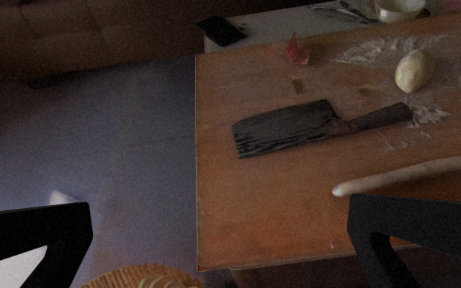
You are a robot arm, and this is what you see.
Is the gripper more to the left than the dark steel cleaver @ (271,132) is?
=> yes
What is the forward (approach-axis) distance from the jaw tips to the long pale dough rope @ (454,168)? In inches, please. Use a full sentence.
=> The fingertips would draw level with the long pale dough rope after a forward move of 10.3 inches.
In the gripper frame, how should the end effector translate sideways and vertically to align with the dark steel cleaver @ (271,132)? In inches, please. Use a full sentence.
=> Aligning the claw with the dark steel cleaver @ (271,132) in the tool frame takes 3.0 inches to the right and 1.7 inches down.
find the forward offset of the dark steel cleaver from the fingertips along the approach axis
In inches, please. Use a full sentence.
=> The gripper's remaining advance to be level with the dark steel cleaver is 14.6 inches.
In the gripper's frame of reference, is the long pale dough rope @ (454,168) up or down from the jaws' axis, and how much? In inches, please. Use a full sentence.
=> The gripper's vertical error to the long pale dough rope @ (454,168), expressed in its own frame, is 2.8 inches down.
